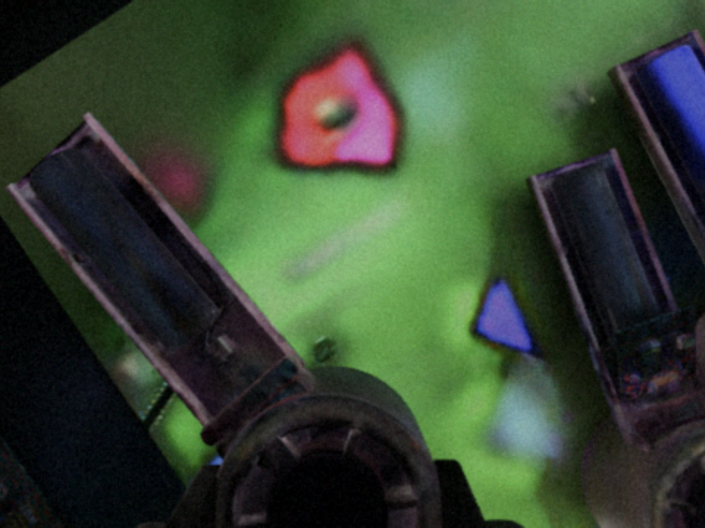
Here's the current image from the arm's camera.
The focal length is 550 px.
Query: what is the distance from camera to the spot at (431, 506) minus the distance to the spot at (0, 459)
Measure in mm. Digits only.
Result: -71
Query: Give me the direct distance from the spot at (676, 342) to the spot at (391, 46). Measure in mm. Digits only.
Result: 149
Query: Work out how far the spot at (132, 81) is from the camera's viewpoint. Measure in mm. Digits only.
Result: 203
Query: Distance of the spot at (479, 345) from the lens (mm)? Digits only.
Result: 227
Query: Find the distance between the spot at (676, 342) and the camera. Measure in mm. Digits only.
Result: 200
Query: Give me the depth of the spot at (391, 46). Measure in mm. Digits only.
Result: 213
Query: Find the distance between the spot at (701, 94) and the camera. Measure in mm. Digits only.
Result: 202
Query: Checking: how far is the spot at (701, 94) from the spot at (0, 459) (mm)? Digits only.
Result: 296
